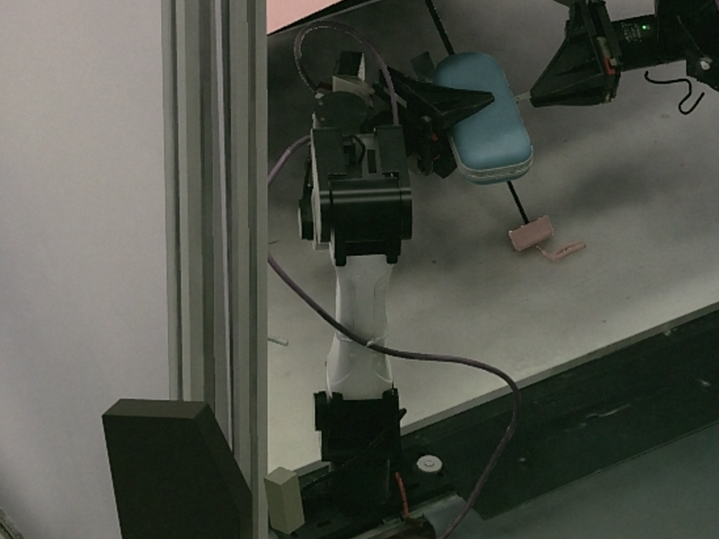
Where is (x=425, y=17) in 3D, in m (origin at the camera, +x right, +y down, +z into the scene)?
(0.082, -0.312, 4.488)

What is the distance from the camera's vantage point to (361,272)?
3.567 meters

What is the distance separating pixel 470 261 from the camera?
4.110 metres

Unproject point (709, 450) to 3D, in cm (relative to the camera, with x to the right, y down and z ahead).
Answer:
(37.3, 19.3, 386.1)

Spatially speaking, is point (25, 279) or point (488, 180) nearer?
point (25, 279)

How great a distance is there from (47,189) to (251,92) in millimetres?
472

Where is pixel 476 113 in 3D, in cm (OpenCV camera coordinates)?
(12.5, -16.7, 387.0)

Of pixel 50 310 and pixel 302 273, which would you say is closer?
pixel 50 310

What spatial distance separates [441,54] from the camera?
4427 millimetres

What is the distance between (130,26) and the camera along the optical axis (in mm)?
3097

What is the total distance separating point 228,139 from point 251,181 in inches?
1.77

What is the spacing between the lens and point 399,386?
3.939 metres

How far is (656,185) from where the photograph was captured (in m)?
4.226

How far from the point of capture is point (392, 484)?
378.7 cm

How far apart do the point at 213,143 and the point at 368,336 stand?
2.140ft

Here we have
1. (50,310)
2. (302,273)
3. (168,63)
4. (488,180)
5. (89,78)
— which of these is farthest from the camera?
(302,273)

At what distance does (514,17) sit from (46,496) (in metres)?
1.087

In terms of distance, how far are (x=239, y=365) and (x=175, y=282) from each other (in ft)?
0.321

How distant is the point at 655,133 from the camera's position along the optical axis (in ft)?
14.129

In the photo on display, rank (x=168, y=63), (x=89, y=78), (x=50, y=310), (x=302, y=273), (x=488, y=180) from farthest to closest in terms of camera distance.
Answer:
(x=302, y=273)
(x=488, y=180)
(x=50, y=310)
(x=89, y=78)
(x=168, y=63)

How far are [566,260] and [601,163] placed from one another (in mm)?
191

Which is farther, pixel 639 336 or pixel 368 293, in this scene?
pixel 639 336

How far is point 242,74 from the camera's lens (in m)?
2.955
